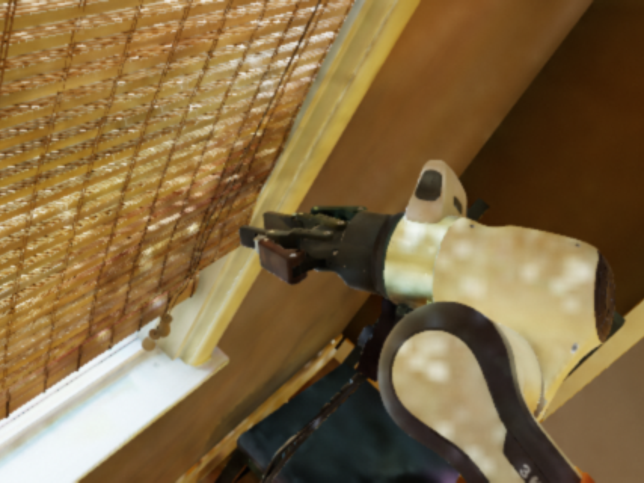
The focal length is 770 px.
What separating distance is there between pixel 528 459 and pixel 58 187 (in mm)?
384

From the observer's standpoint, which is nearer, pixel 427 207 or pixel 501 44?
pixel 427 207

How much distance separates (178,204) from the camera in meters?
0.76

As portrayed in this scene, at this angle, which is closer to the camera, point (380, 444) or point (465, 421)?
point (465, 421)

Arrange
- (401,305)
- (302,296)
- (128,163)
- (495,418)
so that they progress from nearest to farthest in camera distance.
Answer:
(495,418), (128,163), (401,305), (302,296)

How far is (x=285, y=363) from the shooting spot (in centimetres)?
205.1

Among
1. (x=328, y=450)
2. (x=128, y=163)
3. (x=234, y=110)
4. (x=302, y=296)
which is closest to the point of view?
(x=128, y=163)

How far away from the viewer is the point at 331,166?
1.02 m

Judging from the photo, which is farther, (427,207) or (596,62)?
(596,62)

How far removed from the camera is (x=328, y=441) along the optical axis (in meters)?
1.84

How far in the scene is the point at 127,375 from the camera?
1.10m

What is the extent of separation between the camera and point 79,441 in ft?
3.28

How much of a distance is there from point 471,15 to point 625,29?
36.26 inches

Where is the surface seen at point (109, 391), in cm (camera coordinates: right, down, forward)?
(-29.9, 21.1, 106.8)

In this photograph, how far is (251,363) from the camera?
1.61m

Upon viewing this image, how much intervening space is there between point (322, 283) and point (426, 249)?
0.97 m

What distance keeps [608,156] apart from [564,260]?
1450 mm

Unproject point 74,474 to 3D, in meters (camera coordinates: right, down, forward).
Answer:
(-0.315, 0.297, 0.967)

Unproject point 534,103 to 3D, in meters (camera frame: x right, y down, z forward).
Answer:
(0.541, -0.351, 1.969)

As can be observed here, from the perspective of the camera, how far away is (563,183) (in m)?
2.01

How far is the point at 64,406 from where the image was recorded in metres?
1.02

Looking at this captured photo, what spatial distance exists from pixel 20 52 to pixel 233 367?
43.59 inches

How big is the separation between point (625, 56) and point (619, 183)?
312 mm
